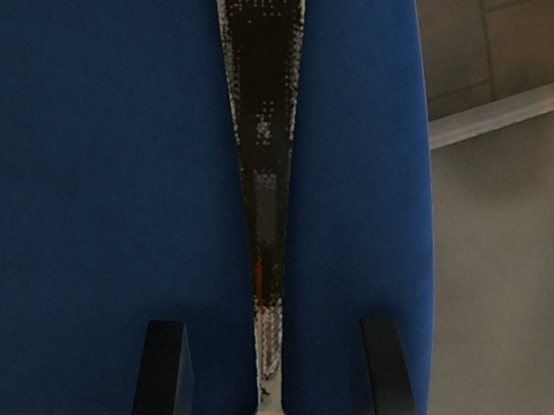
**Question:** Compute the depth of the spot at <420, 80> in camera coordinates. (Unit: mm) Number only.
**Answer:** 90

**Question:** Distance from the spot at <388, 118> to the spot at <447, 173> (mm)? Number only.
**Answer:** 958

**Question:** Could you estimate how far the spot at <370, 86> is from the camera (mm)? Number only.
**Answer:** 85

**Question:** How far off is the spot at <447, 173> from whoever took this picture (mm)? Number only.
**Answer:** 997

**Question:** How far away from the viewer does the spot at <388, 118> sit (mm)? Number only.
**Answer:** 89

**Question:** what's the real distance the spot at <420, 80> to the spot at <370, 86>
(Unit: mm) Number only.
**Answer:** 11

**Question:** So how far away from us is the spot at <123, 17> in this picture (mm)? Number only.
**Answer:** 78

